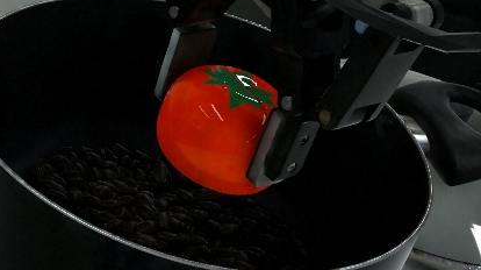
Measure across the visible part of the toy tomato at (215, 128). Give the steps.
True size: about 5.5 cm
Endpoints: (209, 188), (222, 65)
Size in the image = sqrt((222 - 209)^2 + (188 - 65)^2) = 124 px
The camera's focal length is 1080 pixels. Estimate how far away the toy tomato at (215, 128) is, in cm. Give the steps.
Depth = focal length * true size / size in the image = 1080 * 5.5 / 124 = 47.9 cm
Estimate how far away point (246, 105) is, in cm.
44.9
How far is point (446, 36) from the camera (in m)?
0.24
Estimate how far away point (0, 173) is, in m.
0.47
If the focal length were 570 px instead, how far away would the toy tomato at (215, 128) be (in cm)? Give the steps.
Depth = focal length * true size / size in the image = 570 * 5.5 / 124 = 25.3 cm
